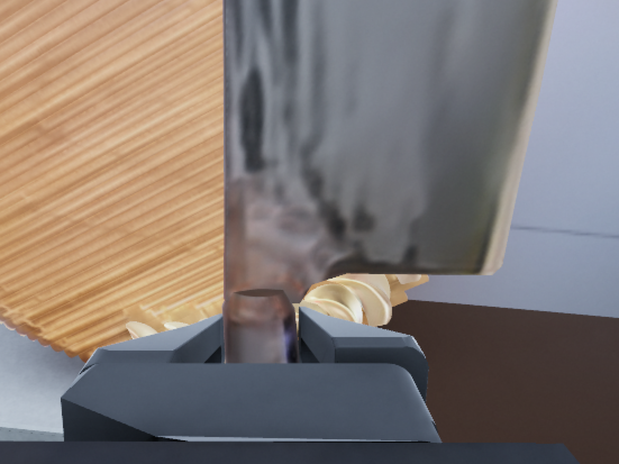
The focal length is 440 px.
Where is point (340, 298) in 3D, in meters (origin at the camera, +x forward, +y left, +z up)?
(0.334, -0.022, -0.048)

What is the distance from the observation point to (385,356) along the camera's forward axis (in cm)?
9.8

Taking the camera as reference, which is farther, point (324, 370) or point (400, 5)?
point (400, 5)

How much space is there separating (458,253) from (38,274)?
307mm

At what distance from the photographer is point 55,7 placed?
0.799 ft

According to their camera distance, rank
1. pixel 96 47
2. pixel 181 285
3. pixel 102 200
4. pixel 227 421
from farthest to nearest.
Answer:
pixel 181 285 → pixel 102 200 → pixel 96 47 → pixel 227 421

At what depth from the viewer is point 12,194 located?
294 mm

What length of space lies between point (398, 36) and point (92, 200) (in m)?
0.252

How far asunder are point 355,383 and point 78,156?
270 mm

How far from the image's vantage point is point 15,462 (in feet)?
0.219

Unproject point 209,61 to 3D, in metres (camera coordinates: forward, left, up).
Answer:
(0.265, 0.063, 0.107)

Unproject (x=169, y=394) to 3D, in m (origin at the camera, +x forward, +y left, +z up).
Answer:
(0.087, 0.028, -0.032)

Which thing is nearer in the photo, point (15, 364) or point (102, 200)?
point (102, 200)

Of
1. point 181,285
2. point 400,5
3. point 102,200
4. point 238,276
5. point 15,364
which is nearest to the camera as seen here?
point 400,5

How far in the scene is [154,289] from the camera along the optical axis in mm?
340

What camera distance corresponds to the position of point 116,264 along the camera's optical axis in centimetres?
32.7

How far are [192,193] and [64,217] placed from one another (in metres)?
0.096

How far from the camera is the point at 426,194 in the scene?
15.2 cm

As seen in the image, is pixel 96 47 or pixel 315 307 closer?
pixel 96 47

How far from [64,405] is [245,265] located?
0.255ft

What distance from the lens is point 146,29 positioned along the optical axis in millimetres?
254

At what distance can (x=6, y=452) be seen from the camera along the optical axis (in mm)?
68
